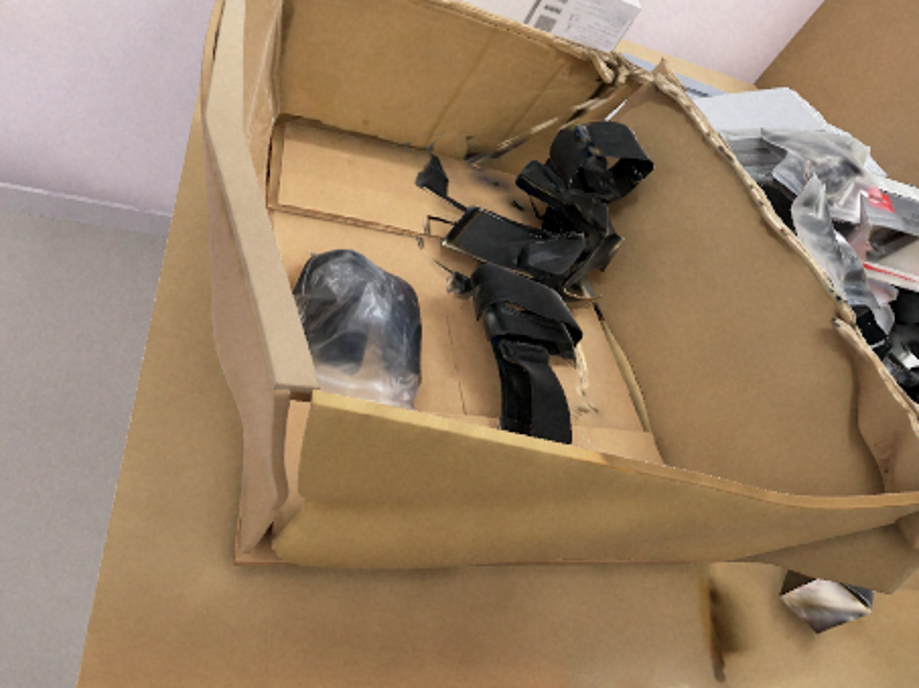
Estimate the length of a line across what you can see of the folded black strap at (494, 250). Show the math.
Physical size ≈ 12.7 cm
Edges: (442, 240), (590, 270)
Size in the image = √((590 - 442)² + (270 - 240)²) = 151 px
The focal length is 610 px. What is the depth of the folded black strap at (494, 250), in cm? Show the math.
Depth = focal length · physical size / size in the image = 610 · 12.7 / 151 = 51.3 cm
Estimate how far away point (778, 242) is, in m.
0.43
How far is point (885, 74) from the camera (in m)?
1.04
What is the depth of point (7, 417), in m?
1.03
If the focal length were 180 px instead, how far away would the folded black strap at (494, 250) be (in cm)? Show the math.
Depth = focal length · physical size / size in the image = 180 · 12.7 / 151 = 15.1 cm
